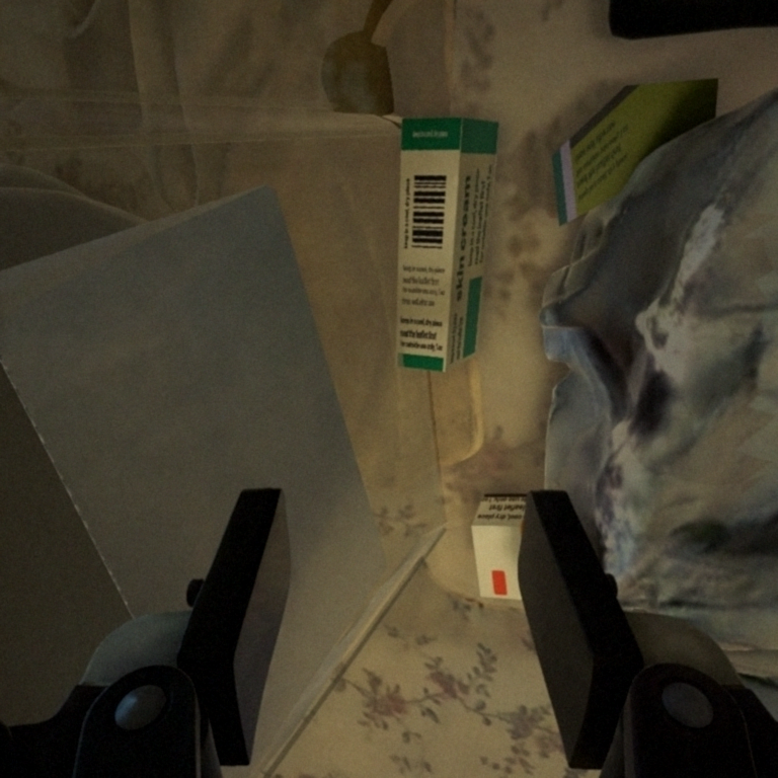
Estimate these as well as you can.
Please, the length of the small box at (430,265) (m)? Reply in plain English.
The estimate for the length of the small box at (430,265) is 0.102m.
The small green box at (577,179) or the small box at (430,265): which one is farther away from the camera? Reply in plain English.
In this photo, of the small green box at (577,179) and the small box at (430,265), the more distant one is the small box.
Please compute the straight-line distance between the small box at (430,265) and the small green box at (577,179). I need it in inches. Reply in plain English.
The vector from the small box at (430,265) to the small green box at (577,179) has a length of 2.6in.
